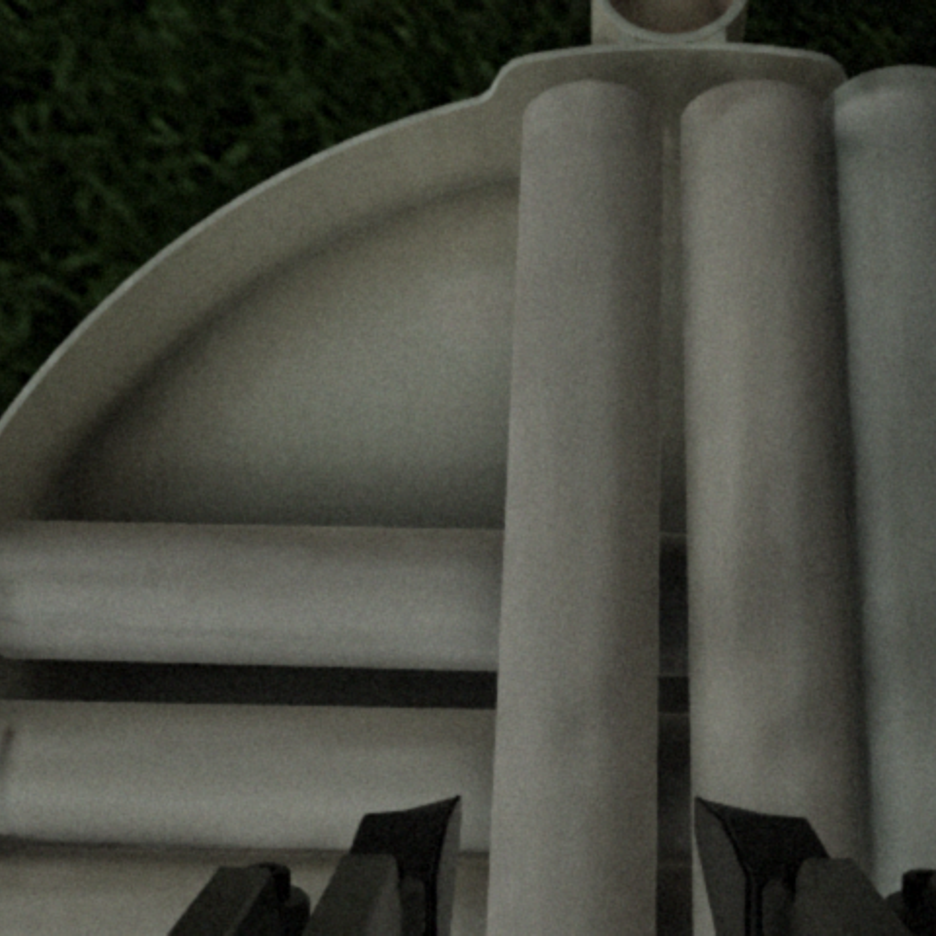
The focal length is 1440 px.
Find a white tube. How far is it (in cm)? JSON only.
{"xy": [207, 574], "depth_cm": 29.3}
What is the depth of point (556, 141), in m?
0.287
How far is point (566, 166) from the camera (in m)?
0.284
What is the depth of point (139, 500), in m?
0.331
